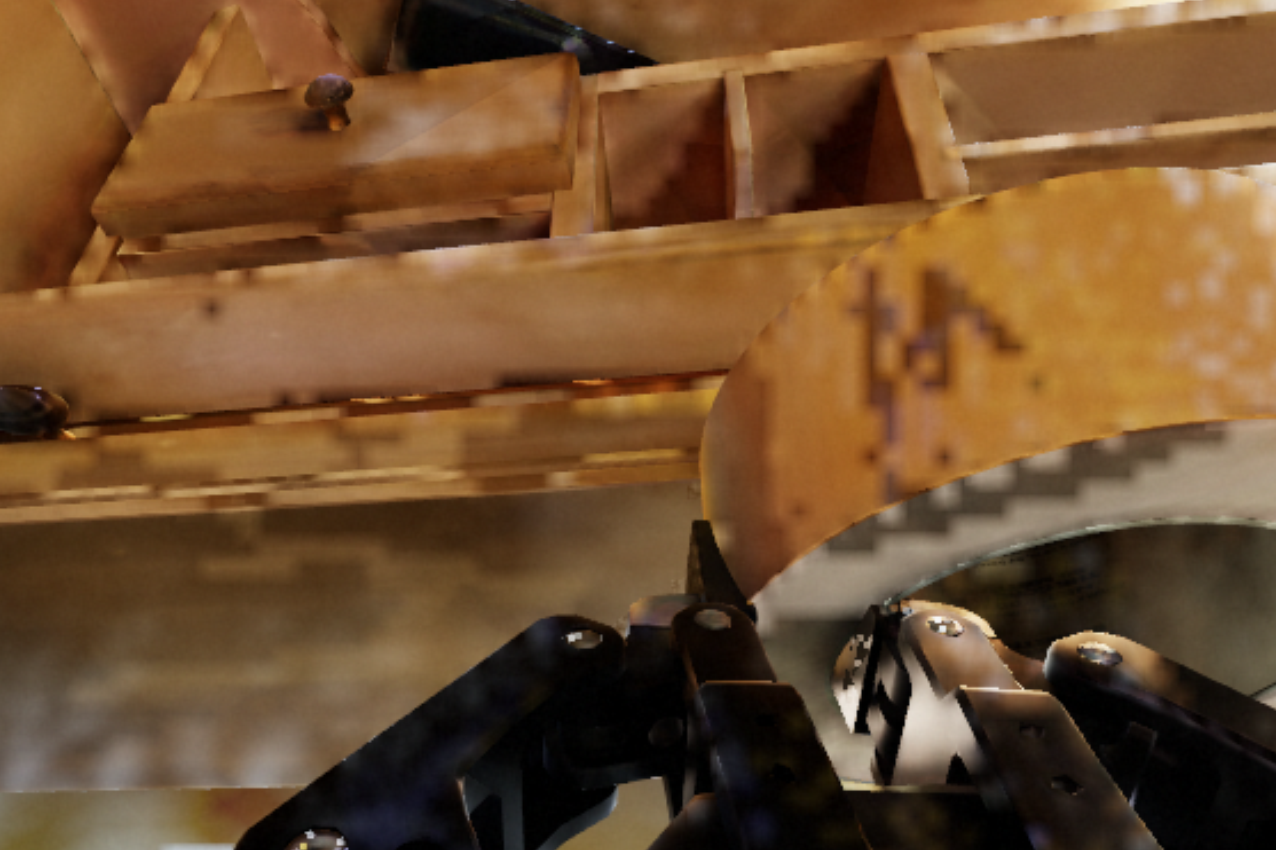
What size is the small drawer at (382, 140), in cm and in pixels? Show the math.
Real span ≈ 21.1 cm
Edges: (112, 170), (579, 119)
Apparent span = √((579 − 112)² + (170 − 119)²) = 470 px
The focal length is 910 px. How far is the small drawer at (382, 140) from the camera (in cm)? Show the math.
Distance = focal length × real span ÷ apparent span = 910 × 21.1 ÷ 470 = 40.9 cm
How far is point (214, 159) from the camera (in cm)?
40.1
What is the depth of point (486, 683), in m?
0.110
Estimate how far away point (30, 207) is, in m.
0.508
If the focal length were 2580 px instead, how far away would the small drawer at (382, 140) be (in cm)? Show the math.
Distance = focal length × real span ÷ apparent span = 2580 × 21.1 ÷ 470 = 115.8 cm
